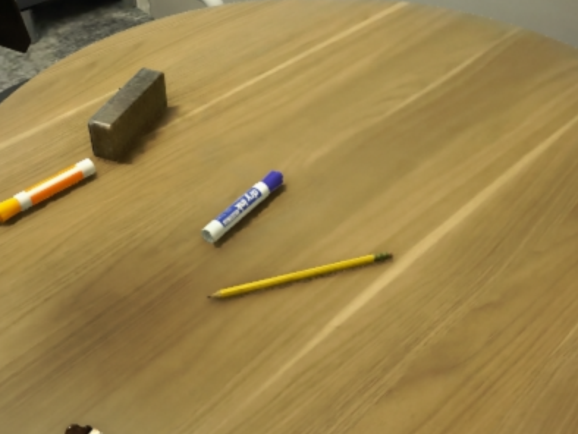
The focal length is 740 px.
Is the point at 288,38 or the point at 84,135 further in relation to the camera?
the point at 288,38

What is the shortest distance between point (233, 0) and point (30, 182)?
59.68 inches

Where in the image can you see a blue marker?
[225,223]

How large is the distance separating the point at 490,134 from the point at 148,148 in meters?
0.408

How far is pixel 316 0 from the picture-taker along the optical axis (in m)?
1.148

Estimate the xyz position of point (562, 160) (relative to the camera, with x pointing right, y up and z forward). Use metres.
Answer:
(0.315, 0.065, 0.856)

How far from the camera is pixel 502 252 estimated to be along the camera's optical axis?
29.16 inches

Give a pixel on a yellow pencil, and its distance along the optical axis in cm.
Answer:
[346,266], 71.4 cm

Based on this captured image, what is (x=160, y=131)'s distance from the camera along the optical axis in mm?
882

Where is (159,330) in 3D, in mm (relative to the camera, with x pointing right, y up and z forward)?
(-115, -101, 657)

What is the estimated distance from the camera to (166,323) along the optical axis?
0.664 meters

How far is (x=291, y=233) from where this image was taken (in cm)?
75.4

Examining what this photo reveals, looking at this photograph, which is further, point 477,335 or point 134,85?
point 134,85

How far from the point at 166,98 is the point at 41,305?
1.106ft

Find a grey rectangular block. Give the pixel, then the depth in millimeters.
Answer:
(150,101), 874 millimeters

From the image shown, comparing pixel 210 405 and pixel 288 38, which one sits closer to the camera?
pixel 210 405

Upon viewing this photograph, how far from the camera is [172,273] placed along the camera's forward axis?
70.9 centimetres

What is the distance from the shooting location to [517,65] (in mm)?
1014

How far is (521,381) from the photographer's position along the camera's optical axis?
24.66 inches

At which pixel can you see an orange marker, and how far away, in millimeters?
[77,173], 796 millimeters

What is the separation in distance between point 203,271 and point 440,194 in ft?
0.907
